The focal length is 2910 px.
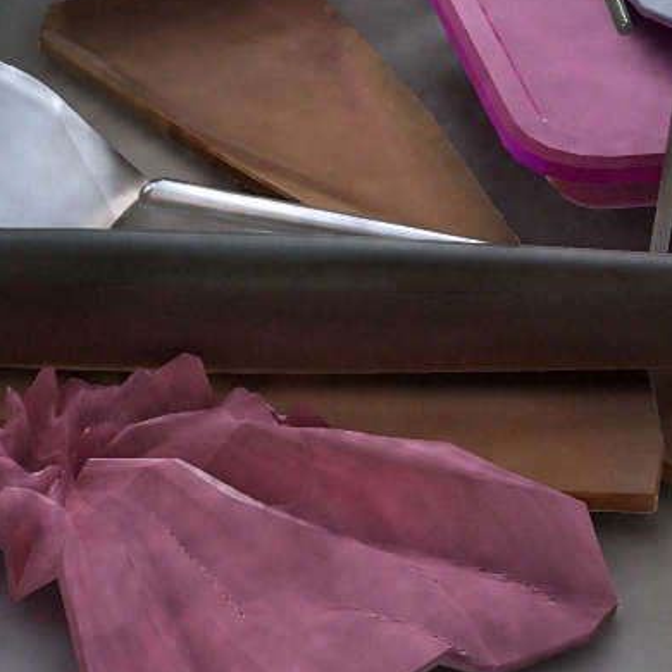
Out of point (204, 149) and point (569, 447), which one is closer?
point (569, 447)

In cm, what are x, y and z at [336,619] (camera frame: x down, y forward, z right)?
(5.5, 56.0, 0.0)

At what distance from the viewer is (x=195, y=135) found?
72.0 centimetres

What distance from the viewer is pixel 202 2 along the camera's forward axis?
776 millimetres

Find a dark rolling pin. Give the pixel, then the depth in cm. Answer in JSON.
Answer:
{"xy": [185, 292], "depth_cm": 61.6}

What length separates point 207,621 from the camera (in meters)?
0.565

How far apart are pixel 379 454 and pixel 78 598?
76 mm

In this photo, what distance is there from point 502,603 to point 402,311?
0.075 m

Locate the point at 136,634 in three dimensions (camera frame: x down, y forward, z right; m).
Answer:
(0.057, 0.551, -0.038)

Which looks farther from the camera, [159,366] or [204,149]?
[204,149]

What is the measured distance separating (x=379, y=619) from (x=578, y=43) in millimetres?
229

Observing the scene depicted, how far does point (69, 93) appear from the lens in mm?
745

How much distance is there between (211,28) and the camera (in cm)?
76.5

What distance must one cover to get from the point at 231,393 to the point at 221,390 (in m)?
0.012

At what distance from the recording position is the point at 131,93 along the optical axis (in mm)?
735

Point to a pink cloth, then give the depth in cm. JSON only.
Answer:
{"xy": [255, 528], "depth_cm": 58.2}

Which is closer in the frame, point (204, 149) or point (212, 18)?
point (204, 149)

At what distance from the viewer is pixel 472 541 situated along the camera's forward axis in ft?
1.936

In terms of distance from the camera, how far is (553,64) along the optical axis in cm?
72.8
